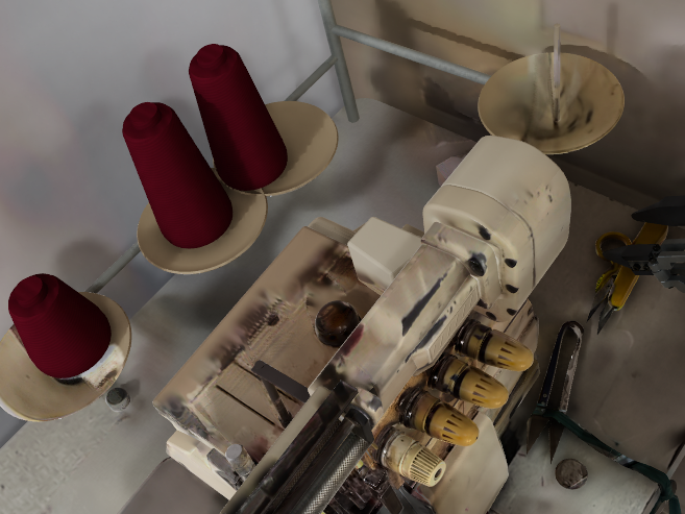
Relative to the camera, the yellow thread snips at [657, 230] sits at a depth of 707 millimeters.
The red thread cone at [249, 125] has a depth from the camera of 663 millimeters.
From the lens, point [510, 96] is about 675 millimeters away.
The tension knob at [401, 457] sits 473 millimeters from the camera.
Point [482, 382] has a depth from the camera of 488 millimeters.
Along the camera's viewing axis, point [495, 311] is 465 millimeters out.
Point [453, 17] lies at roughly 790 millimeters from the camera.
